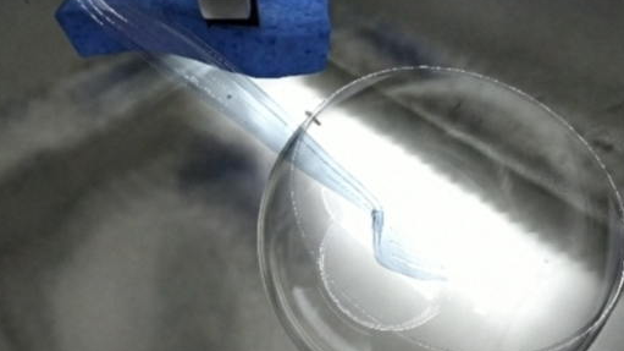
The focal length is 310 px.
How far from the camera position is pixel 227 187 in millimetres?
195

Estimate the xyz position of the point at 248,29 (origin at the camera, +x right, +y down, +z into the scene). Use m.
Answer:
(-0.027, -0.060, 0.126)

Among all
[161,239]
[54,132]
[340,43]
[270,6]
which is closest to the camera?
[270,6]

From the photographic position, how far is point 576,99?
188mm

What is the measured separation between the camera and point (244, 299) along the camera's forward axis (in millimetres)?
164

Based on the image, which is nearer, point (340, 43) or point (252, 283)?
point (252, 283)

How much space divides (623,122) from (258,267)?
0.223m

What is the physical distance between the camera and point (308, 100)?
234mm

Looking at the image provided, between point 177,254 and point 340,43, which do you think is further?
point 340,43

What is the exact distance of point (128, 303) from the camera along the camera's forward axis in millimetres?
163

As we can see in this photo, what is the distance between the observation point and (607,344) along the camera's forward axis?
153 mm

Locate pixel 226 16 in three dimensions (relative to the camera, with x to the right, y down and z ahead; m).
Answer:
(-0.032, -0.058, 0.112)

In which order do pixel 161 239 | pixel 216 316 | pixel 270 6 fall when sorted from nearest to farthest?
pixel 270 6, pixel 216 316, pixel 161 239

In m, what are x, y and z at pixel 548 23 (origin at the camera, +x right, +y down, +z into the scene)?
(0.131, -0.084, 0.175)

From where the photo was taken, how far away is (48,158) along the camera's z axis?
7.88 inches

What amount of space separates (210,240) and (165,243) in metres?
0.027

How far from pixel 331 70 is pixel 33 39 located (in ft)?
0.650

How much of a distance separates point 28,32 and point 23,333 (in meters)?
0.169

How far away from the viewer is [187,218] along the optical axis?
0.611 feet

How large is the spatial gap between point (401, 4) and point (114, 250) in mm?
250

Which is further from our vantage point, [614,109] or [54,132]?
[54,132]

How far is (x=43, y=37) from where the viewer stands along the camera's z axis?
18.6cm

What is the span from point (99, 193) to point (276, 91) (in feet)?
0.460
